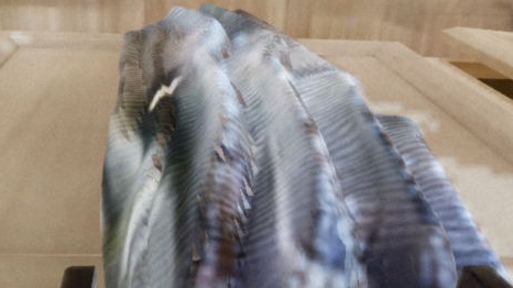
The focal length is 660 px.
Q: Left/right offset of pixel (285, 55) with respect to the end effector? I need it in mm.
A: Right by 43 mm.
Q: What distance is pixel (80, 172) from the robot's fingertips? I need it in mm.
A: About 264 mm.
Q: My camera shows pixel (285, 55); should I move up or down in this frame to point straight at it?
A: Up.
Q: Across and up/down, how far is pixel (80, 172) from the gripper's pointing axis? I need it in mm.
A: Left by 77 mm / down by 45 mm.
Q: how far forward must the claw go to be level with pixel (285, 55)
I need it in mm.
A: About 212 mm.
